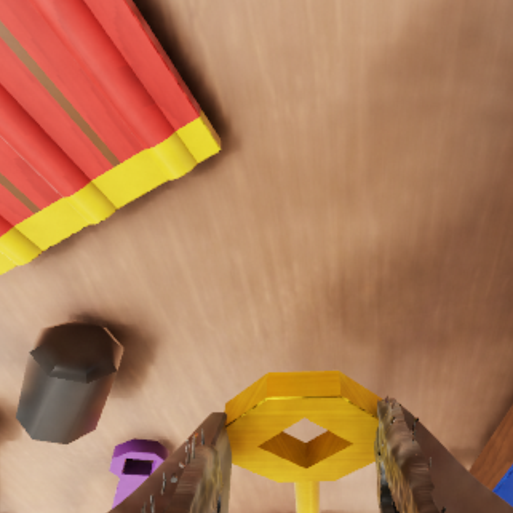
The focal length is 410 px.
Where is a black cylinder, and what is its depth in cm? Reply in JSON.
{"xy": [64, 376], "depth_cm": 10.7}
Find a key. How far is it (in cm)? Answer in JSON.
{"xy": [347, 413], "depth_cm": 8.6}
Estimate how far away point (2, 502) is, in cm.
17.6
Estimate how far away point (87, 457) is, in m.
0.17
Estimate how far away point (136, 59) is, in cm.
7.7
